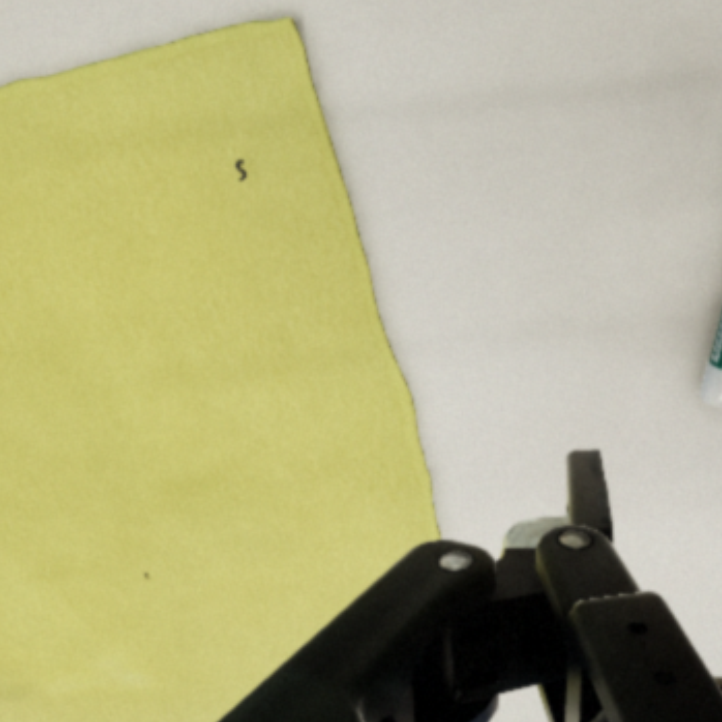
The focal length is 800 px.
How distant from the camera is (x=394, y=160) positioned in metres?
0.32

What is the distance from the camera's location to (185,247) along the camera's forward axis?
0.34m

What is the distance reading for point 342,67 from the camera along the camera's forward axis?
0.31 meters

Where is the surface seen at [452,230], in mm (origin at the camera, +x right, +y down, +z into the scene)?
(38, -52, 326)

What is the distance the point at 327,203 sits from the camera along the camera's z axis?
0.33 metres

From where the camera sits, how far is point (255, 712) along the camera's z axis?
8.8 cm

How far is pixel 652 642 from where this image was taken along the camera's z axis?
0.09 metres

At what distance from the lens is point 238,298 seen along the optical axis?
351mm

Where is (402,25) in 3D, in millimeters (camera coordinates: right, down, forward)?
(17, -117, 297)

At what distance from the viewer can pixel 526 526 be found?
0.436 ft

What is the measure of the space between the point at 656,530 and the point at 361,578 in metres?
0.15

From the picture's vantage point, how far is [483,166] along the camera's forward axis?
312 mm

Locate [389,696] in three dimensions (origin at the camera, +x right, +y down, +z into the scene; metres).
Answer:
(0.004, 0.041, 0.096)
